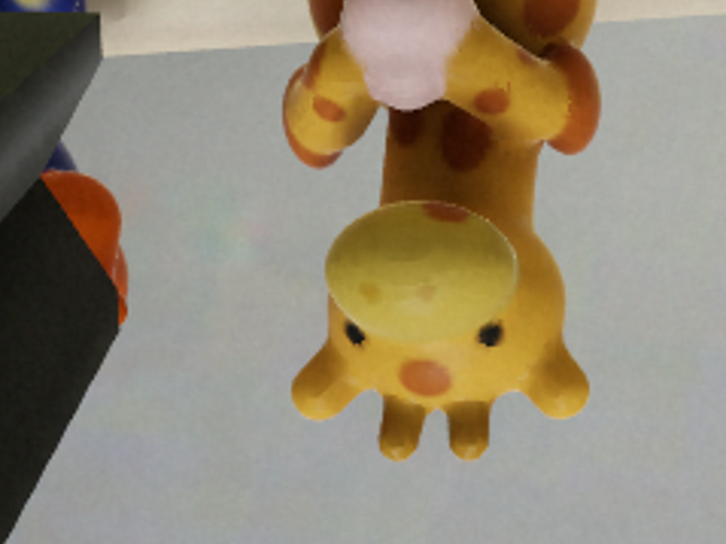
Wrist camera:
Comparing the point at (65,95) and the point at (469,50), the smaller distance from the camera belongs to the point at (65,95).
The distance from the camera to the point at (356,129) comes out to 143mm.
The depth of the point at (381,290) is 131mm.
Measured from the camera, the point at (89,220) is 154mm away.
